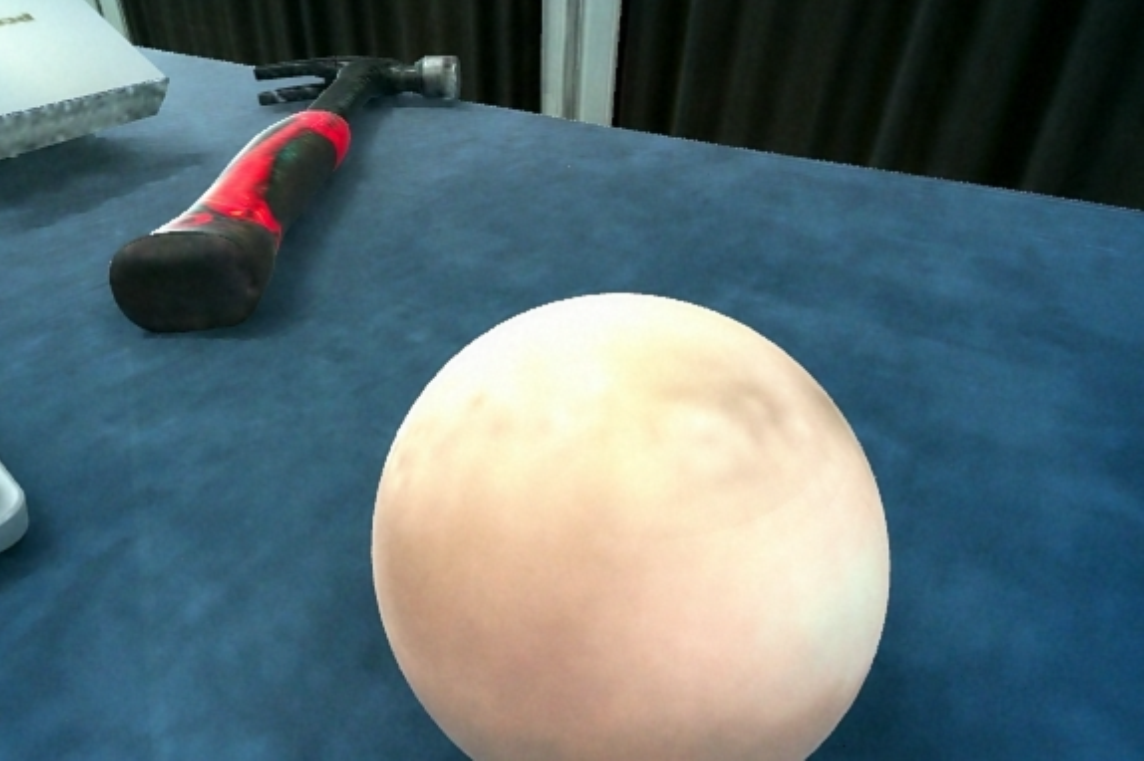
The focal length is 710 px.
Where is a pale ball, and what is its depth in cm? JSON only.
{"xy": [535, 497], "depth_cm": 6.6}
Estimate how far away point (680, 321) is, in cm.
7.9
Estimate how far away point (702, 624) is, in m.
0.062
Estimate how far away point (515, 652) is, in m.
0.066
